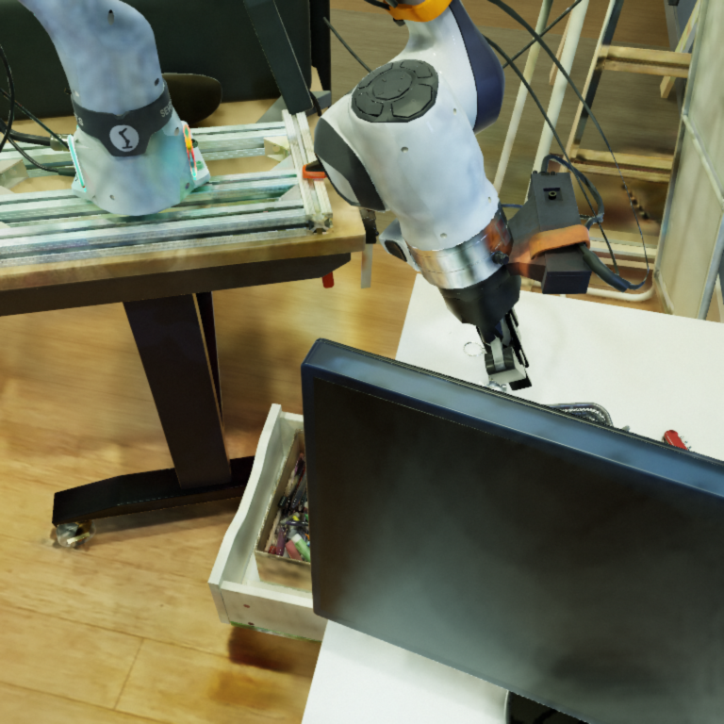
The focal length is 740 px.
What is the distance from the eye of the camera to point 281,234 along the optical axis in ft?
3.39

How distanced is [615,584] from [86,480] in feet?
4.85

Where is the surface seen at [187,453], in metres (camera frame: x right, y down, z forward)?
(-0.330, 0.173, 1.391)

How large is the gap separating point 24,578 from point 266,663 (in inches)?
21.27

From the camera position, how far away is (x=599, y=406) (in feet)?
2.47

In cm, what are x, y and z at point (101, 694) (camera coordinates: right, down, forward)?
(-48.7, 62.1, 137.7)

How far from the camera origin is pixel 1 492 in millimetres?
1650

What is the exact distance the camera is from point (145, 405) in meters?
1.81

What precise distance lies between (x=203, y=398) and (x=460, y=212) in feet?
2.60

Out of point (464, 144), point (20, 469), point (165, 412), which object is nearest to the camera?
point (464, 144)

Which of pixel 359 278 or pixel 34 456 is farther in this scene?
pixel 359 278

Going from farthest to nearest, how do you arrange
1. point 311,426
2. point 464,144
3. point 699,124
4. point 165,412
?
point 699,124 → point 165,412 → point 464,144 → point 311,426

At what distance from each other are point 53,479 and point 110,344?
41.3 centimetres

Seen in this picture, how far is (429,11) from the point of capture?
23.37 inches

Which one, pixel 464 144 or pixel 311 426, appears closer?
pixel 311 426

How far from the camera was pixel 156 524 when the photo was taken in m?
1.60

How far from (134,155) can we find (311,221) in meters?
0.25

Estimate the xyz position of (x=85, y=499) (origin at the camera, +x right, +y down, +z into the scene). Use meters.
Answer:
(-0.556, 0.275, 1.480)

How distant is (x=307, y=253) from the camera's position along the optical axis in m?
1.06

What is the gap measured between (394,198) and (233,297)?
1529mm

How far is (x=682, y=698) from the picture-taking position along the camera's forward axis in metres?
0.49

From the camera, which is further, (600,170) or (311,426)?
(600,170)

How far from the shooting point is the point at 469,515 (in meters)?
0.43
